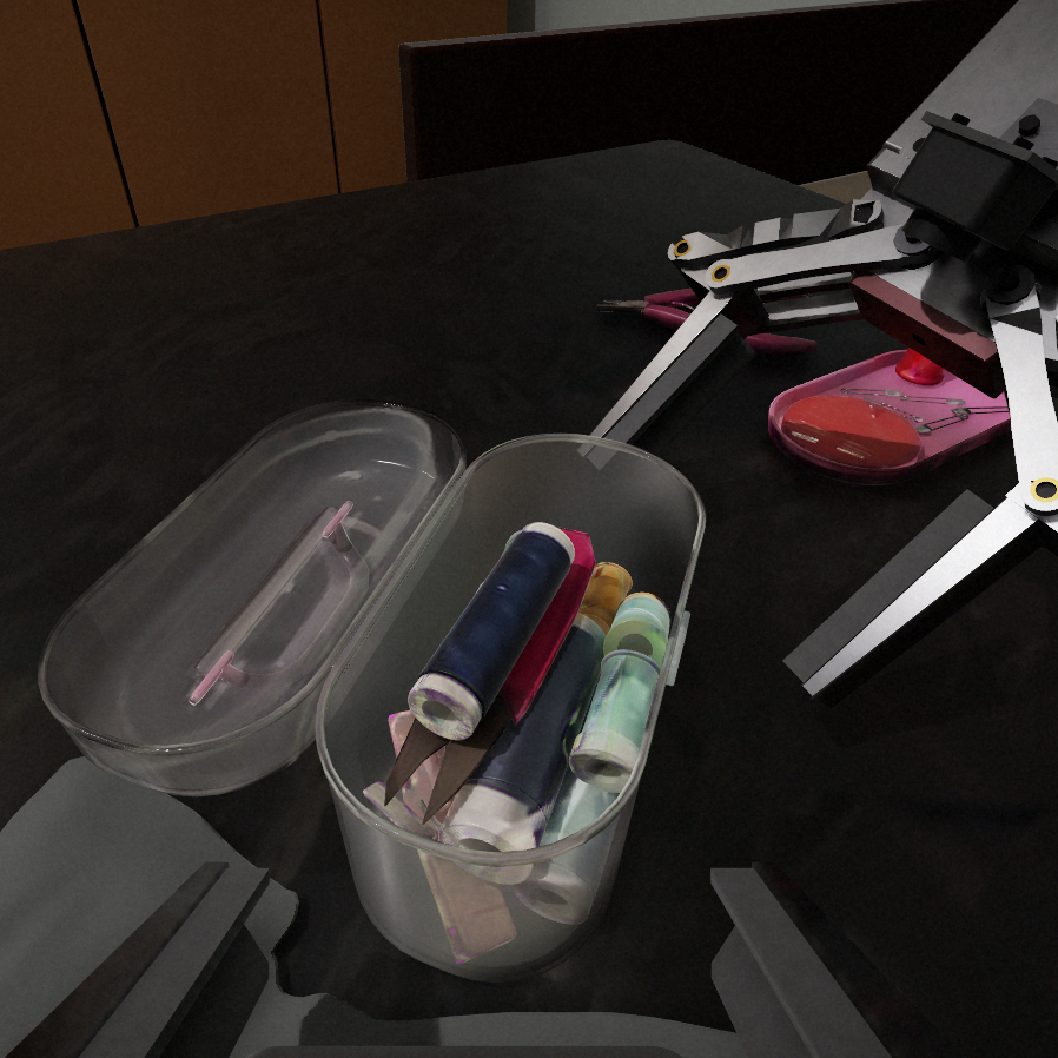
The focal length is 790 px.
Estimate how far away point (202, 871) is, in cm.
13.7
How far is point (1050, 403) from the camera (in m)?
0.183
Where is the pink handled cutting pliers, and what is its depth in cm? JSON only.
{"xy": [663, 311], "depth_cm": 40.1}
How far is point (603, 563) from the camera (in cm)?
24.8
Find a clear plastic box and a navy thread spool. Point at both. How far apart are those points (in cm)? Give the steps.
Clear plastic box: pixel (299, 572), depth: about 21.6 cm
Navy thread spool: pixel (544, 562), depth: about 19.6 cm
Difference in the image plane: about 6.5 cm
Depth difference = 21.6 - 19.6 = 2.0 cm
Total distance = sqrt(difference in the image plane^2 + depth difference^2) = sqrt(6.5^2 + 2.0^2) = 6.8 cm
